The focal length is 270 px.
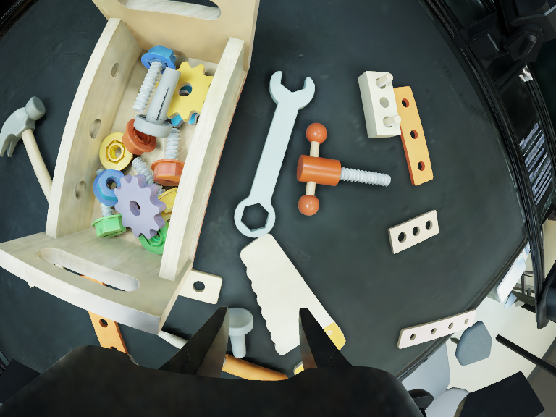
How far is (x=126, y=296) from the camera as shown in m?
0.128

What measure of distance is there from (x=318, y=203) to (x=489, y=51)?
31.0cm

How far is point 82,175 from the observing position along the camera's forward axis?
0.182 metres

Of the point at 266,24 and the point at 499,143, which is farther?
the point at 499,143

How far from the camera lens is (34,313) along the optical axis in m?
0.220

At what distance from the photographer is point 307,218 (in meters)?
0.260

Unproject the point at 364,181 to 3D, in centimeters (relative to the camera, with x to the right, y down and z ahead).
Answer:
(8.4, -2.6, 25.0)

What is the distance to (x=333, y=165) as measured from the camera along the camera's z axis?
0.769 feet

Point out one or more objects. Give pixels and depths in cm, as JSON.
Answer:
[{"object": "toy vise screw", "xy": [325, 171], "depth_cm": 23.2}, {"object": "grey wrench", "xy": [297, 100], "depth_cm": 23.8}, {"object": "long wooden strip", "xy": [418, 337], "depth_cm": 29.6}, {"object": "grey screw", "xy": [162, 98], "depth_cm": 18.5}]

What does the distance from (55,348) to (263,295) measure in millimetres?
292

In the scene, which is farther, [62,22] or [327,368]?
[62,22]

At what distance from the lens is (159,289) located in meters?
0.152

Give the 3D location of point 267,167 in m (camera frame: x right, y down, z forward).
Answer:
(-0.009, -0.037, 0.240)

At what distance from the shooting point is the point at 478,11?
27.6 centimetres

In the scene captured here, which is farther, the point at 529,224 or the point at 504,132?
the point at 529,224

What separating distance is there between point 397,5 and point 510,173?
30.1 centimetres

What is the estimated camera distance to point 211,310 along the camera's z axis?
0.254 metres

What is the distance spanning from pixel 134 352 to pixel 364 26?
0.460 meters
